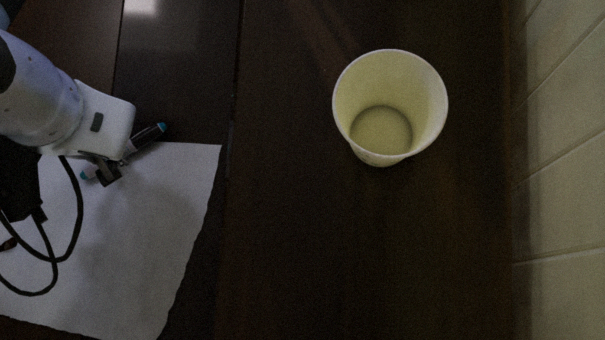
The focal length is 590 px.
Give the depth of the paper cup at <380, 103> relative to the camera. In centimetres, please. Format: JSON
Answer:
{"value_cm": 57.0}
How far does pixel <293, 143> lie from the point of view of this shot? In centimetres, please. Format: JSON
Answer:
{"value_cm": 57.9}
How far is pixel <36, 69> from me, looking through this camera? In centimetres, please. Format: JSON
Answer:
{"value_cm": 52.4}
I want the one farther from the camera, pixel <136, 97> or pixel <394, 135>. Format: JSON
Answer:
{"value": "pixel <136, 97>"}
Give me the range from the camera to pixel <4, 264>. In centimetres, please. Format: JSON
Answer:
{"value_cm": 83.5}
Find the real distance, not the image one, between the paper cup at <380, 103> and pixel <4, 264>. In centimetres, please. Format: JSON
Answer:
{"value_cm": 59.3}
Is pixel <523, 2> out past 33 centimetres from the camera? Format: JSON
Answer:
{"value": true}
Measure how far pixel <394, 135> and pixel <136, 97> are from each other. In centimetres, please. Format: JSON
Answer:
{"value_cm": 45.5}
